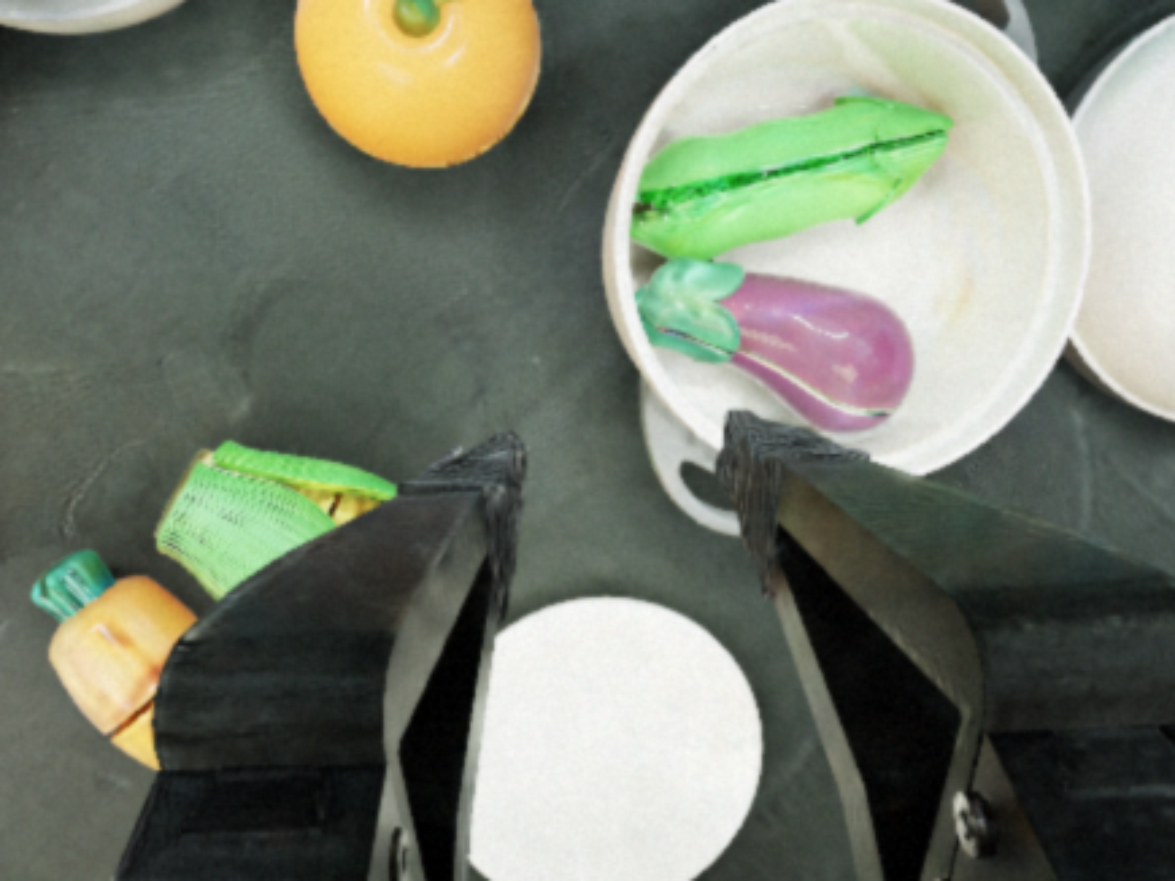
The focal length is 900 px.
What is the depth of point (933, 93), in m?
0.238
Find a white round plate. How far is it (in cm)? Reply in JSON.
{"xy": [587, 822], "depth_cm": 28.0}
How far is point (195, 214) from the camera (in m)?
0.249
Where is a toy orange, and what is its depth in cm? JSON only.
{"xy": [371, 25], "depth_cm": 19.8}
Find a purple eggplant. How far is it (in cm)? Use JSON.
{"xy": [822, 325], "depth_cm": 23.4}
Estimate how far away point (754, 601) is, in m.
0.280
